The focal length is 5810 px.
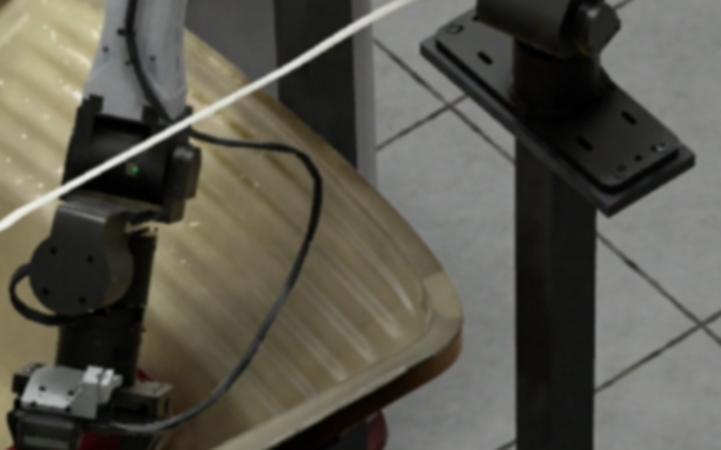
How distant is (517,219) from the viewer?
13.872ft

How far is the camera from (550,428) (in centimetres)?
435.0

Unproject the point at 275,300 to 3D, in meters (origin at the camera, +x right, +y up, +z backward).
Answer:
(-0.060, -0.053, -4.090)

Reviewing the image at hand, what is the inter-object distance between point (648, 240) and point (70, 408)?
1.42 meters

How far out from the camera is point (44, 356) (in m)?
4.20

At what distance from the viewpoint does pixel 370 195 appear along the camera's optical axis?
161.36 inches

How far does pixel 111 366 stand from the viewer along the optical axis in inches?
155.46

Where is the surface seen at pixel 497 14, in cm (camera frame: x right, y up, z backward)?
(9.5, 14.5, -402.5)

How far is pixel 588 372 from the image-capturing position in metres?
4.34

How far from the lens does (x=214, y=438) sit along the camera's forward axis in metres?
4.08

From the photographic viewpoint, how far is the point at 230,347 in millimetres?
4082

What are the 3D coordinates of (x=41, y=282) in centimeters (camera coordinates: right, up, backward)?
(-21.3, -3.9, -387.7)

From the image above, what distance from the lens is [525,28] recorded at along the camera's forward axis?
401.8 cm

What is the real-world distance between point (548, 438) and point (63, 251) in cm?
61.2
